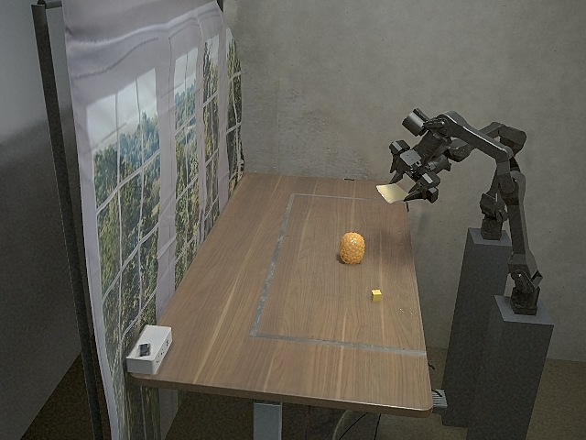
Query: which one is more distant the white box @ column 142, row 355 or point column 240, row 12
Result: point column 240, row 12
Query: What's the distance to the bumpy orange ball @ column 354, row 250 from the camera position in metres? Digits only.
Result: 1.94
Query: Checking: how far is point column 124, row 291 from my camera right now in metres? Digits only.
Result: 1.38
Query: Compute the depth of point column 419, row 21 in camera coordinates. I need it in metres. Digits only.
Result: 2.41
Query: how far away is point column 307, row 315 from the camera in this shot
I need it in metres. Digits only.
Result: 1.69
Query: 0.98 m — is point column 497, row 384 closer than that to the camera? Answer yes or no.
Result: no
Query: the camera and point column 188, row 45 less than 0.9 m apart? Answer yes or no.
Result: no
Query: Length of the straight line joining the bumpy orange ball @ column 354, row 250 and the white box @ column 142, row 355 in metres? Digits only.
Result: 0.80
